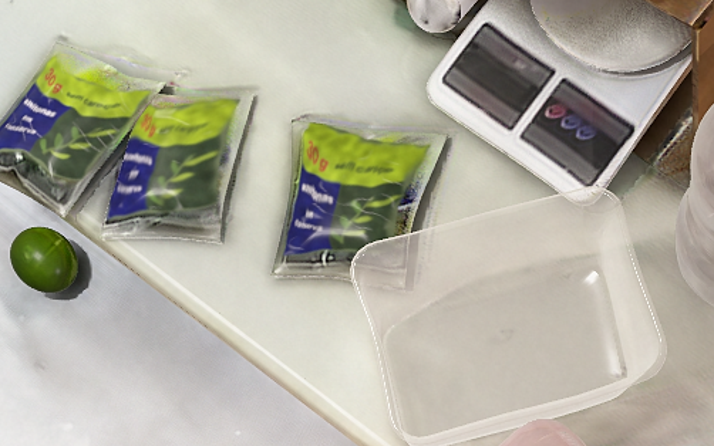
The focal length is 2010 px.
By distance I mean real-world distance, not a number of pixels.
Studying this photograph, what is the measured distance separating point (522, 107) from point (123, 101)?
0.302 metres

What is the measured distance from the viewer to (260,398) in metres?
1.545

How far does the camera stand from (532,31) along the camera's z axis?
1.470 m

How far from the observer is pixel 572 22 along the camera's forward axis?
1449 mm

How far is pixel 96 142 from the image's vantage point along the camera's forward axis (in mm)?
1508

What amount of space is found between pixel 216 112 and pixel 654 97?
1.067ft

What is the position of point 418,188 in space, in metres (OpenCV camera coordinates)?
(0.045, -0.025, 1.464)

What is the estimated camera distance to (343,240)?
1450mm

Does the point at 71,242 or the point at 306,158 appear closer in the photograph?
the point at 306,158

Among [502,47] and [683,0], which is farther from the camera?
[502,47]

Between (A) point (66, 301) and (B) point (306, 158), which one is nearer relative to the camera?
(B) point (306, 158)

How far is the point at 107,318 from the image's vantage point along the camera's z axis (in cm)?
158.6

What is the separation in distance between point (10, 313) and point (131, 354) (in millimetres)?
107

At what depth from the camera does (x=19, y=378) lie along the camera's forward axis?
1580mm

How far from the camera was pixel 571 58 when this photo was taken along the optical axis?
1458 millimetres

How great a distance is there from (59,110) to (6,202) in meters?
0.148

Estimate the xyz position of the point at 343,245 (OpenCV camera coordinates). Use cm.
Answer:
(-1.0, 1.6, 145.0)
